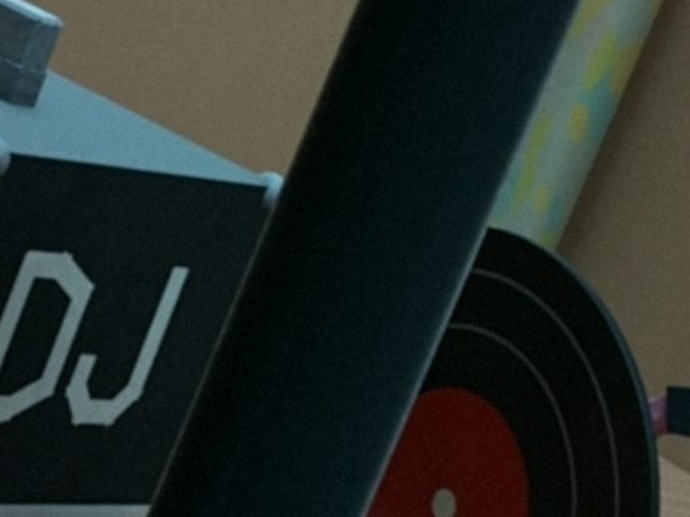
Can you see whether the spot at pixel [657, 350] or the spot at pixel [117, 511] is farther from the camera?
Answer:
the spot at pixel [657, 350]
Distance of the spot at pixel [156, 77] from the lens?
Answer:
1.46 m
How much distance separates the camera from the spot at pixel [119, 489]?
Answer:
1.12 m
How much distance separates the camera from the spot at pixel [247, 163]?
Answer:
1.50 m
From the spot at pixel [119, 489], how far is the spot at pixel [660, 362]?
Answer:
0.47 m
